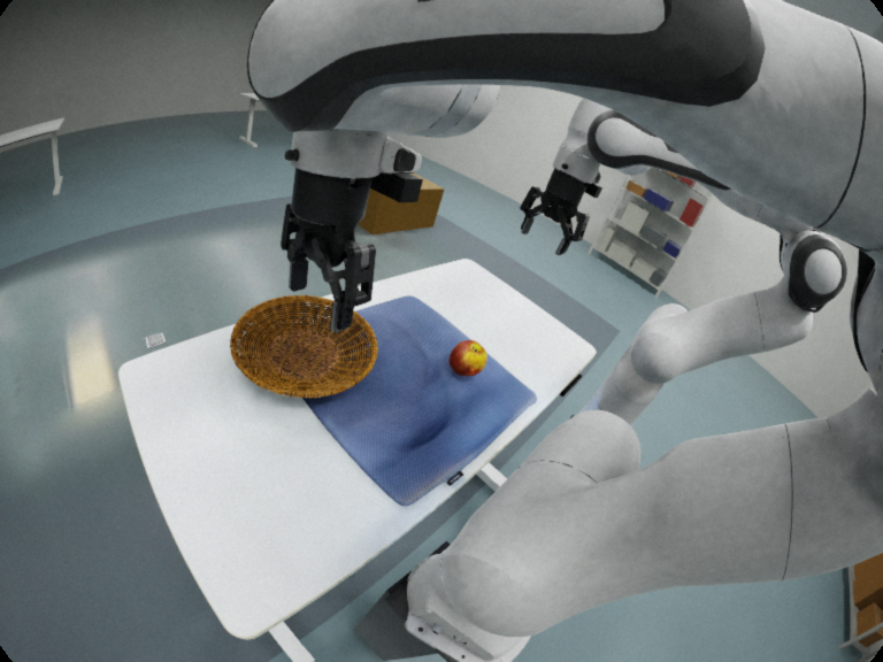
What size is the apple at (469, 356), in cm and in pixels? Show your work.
Physical span ≈ 7.9 cm
Edges: (454, 372), (481, 345)
Span in the image = √((481 − 454)² + (372 − 345)²) = 38 px
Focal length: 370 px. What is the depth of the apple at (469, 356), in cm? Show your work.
Depth = focal length × physical span ÷ span in the image = 370 × 7.9 ÷ 38 = 76.9 cm
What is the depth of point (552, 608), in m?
0.187
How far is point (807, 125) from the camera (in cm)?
7.3
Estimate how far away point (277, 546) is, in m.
0.418
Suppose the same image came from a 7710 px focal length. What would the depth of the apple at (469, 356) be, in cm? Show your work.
Depth = focal length × physical span ÷ span in the image = 7710 × 7.9 ÷ 38 = 1602.9 cm
